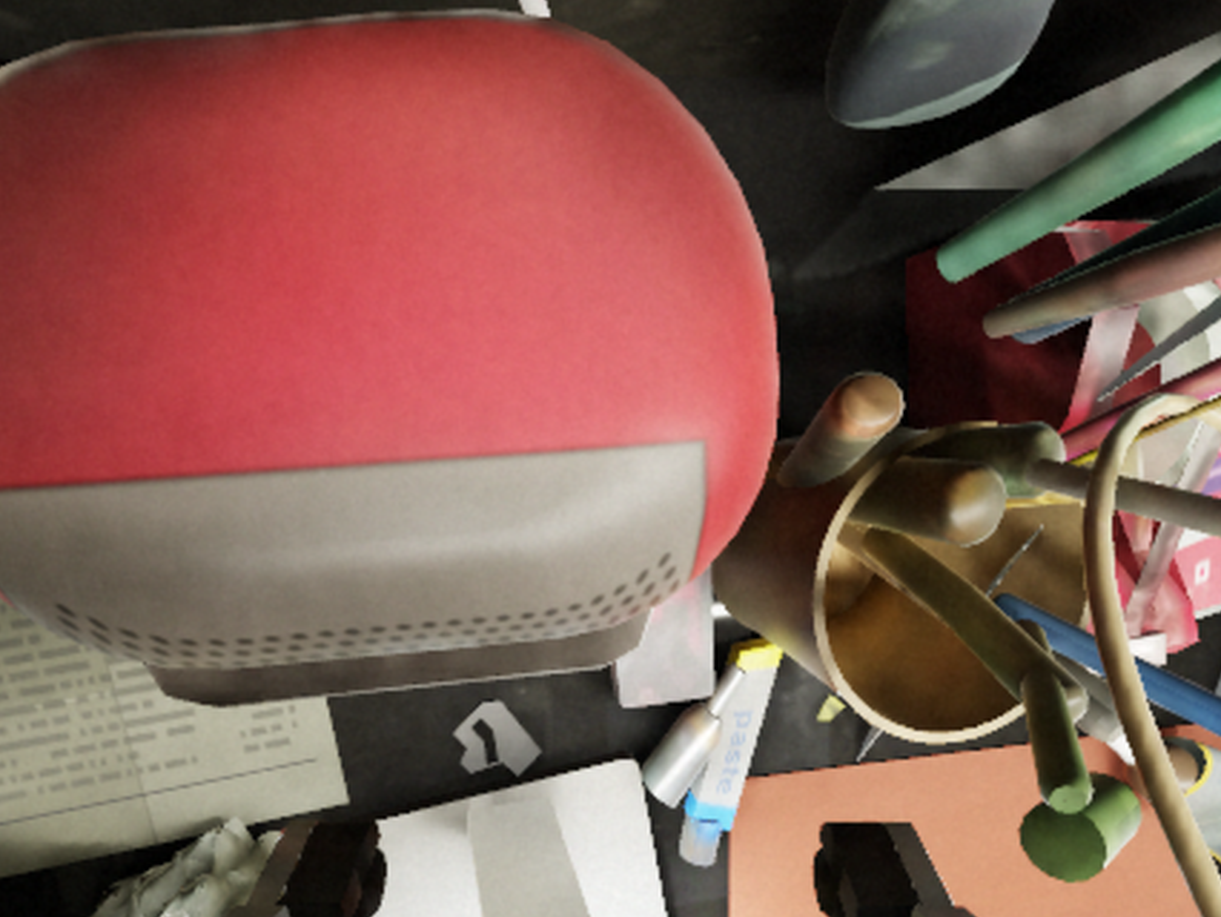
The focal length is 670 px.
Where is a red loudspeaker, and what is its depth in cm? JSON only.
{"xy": [173, 259], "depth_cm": 7.6}
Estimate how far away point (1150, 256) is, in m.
0.151
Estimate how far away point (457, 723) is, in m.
0.270
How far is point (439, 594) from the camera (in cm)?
9.0
